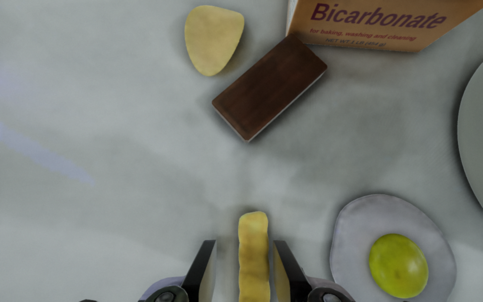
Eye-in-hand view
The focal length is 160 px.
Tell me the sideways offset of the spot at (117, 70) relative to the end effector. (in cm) 8.7 cm left, more or less.
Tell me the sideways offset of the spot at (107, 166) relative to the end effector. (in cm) 8.6 cm left, more or less.
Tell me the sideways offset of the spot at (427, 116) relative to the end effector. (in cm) 11.7 cm right, more or less.
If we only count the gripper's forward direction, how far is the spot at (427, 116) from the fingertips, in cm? Estimated 0.7 cm.
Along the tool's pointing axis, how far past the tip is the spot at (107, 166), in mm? Roughly 10 mm ahead of the tips.
